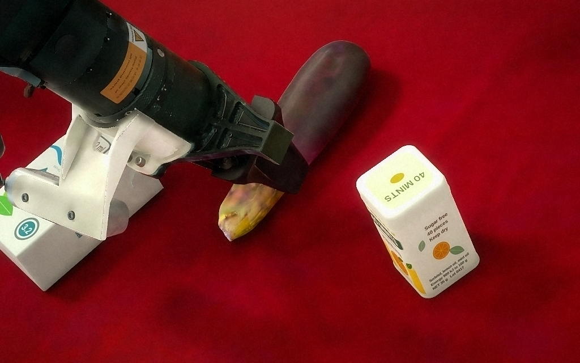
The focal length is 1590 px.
[request] What depth does the camera see pixel (193, 336) at?
[reply] Somewhere near 99.2cm.
[request] i need the depth for pixel (318, 65)
[reply] It's 104.8cm away.
[request] How far does the camera sit from pixel (285, 34)?
[reply] Its depth is about 114.2cm.
[request] How far from pixel (84, 316) is pixel (318, 65)?
[reply] The distance is about 22.4cm.
[request] Please report the distance between the lens and pixel (84, 316).
[reply] Maybe 103.4cm.
[request] How far off is pixel (487, 153) from whoever took this picture?
[reply] 100.5cm or so.
[request] How far off is pixel (470, 244) from whoever took this picture?
[reply] The depth is 94.0cm.
